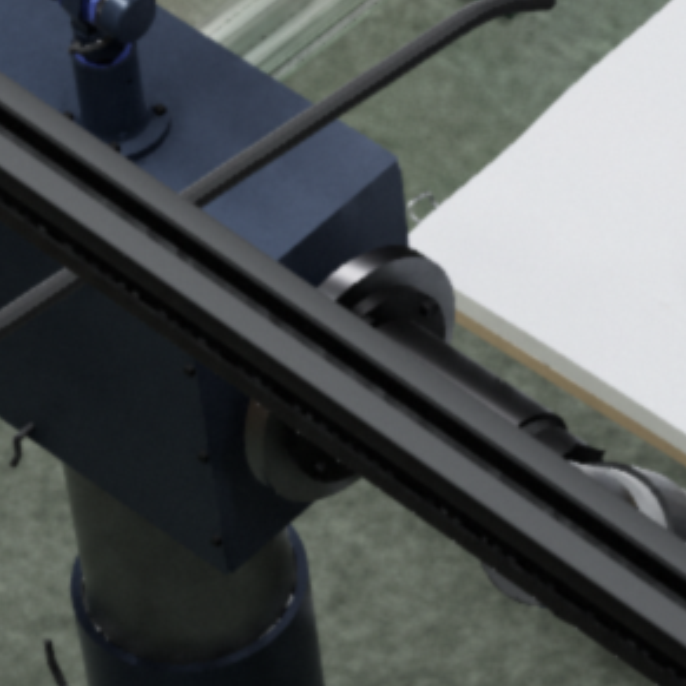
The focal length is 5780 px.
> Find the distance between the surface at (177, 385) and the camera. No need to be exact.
3.4 m
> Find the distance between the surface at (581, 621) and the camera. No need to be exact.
2.3 m
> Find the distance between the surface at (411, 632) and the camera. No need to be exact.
4.8 m
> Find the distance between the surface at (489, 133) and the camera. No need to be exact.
5.2 m
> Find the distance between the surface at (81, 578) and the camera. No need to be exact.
3.8 m
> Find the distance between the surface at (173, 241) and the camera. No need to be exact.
2.4 m
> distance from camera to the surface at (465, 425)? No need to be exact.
2.3 m
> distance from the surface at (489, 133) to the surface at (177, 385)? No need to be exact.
1.8 m
